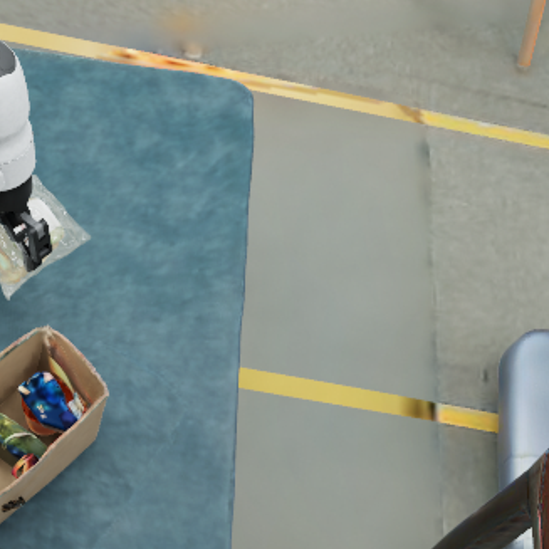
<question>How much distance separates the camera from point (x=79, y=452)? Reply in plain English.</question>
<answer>About 5.2 ft.</answer>
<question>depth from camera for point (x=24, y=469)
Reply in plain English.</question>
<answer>Estimated at 5.0 ft.</answer>
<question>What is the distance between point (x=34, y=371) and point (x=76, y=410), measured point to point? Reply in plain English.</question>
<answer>They're about 0.4 ft apart.</answer>
